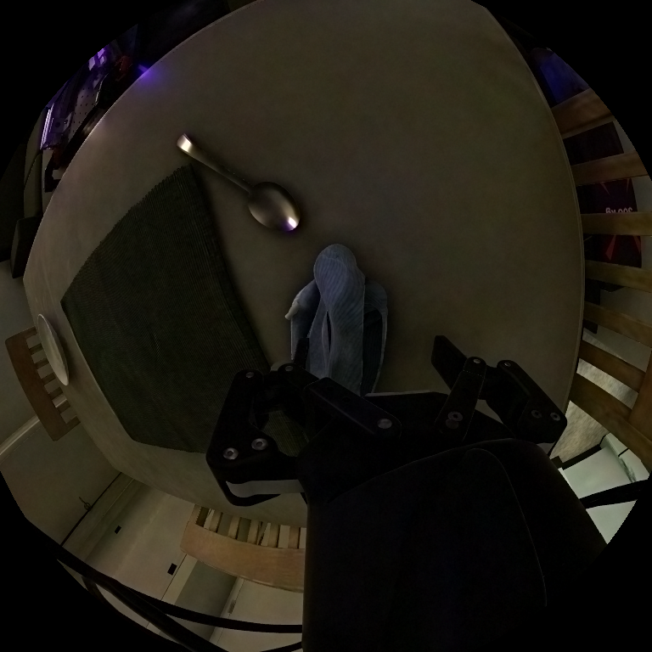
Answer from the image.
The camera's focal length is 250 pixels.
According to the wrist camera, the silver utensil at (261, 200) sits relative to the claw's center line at 102 mm up.
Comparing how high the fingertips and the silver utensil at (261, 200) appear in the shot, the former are lower.
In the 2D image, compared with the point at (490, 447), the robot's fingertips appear higher.
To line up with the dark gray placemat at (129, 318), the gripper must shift left.
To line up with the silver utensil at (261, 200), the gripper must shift left.
